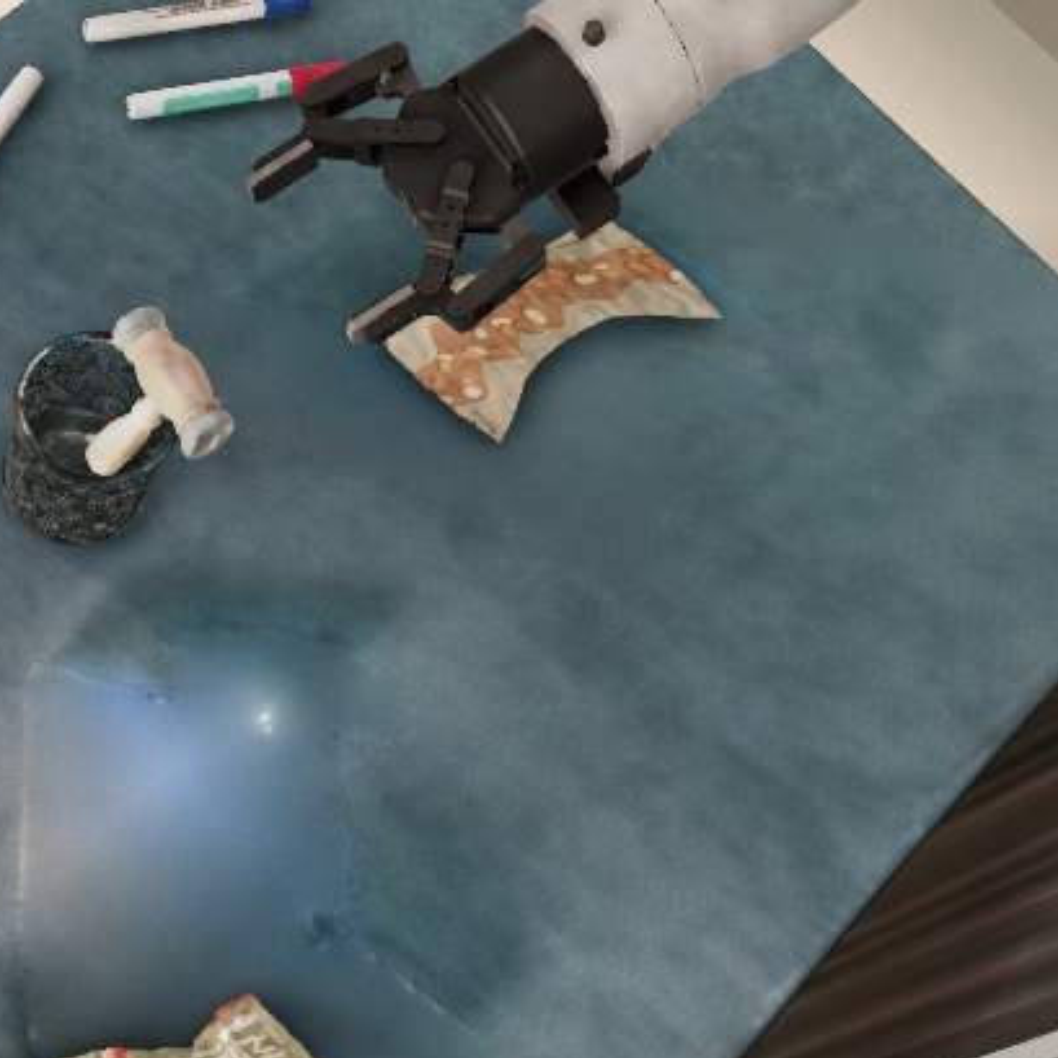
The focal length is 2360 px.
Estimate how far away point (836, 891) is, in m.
1.325
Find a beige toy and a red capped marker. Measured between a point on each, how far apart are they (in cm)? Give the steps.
Beige toy: at (179, 373), depth ≈ 120.5 cm
Red capped marker: at (179, 97), depth ≈ 141.1 cm
Difference in the image plane ≈ 18.2 cm
Depth difference = 141.1 - 120.5 = 20.6 cm
Distance = √(difference in the image plane² + depth difference²) = √(18.2² + 20.6²) = 27.5 cm
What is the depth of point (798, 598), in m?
1.387
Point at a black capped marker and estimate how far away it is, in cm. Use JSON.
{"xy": [27, 81], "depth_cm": 139.4}
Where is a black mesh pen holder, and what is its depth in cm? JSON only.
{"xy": [94, 510], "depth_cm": 126.5}
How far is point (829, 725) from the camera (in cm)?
136.1
